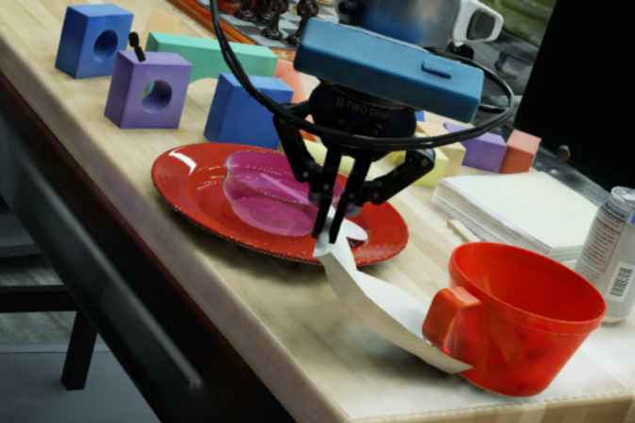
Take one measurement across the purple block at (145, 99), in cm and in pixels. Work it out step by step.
Real size ≈ 8.4 cm
Edges: (140, 128), (156, 52)
Size in pixels = √((156 - 140)² + (128 - 52)²) = 78 px
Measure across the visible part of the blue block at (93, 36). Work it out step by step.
Real size ≈ 8.9 cm
Edges: (85, 78), (101, 3)
Size in pixels = √((101 - 85)² + (78 - 3)²) = 77 px
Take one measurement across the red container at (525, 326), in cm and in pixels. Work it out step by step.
Real size ≈ 12.4 cm
Edges: (440, 290), (577, 349)
Size in pixels = √((577 - 440)² + (349 - 290)²) = 149 px
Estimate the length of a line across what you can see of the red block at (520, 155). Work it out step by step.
Real size ≈ 3.5 cm
Edges: (505, 150), (533, 159)
Size in pixels = √((533 - 505)² + (159 - 150)²) = 29 px
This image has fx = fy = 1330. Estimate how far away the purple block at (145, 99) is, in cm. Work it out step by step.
Depth = focal length × real size / size in pixels = 1330 × 8.4 / 78 = 143.2 cm
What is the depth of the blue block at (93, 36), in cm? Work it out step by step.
Depth = focal length × real size / size in pixels = 1330 × 8.9 / 77 = 153.7 cm
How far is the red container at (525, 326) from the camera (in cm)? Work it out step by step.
Depth = focal length × real size / size in pixels = 1330 × 12.4 / 149 = 110.7 cm
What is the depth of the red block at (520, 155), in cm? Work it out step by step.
Depth = focal length × real size / size in pixels = 1330 × 3.5 / 29 = 160.5 cm
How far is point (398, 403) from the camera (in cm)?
103.5
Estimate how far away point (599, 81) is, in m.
2.164
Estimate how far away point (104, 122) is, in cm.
141.6
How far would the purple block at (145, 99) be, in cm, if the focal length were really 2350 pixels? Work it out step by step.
Depth = focal length × real size / size in pixels = 2350 × 8.4 / 78 = 253.1 cm
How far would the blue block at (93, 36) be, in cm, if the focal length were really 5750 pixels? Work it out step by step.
Depth = focal length × real size / size in pixels = 5750 × 8.9 / 77 = 664.6 cm
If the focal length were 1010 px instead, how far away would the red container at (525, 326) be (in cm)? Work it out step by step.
Depth = focal length × real size / size in pixels = 1010 × 12.4 / 149 = 84.1 cm
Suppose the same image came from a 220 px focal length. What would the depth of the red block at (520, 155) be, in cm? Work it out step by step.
Depth = focal length × real size / size in pixels = 220 × 3.5 / 29 = 26.6 cm
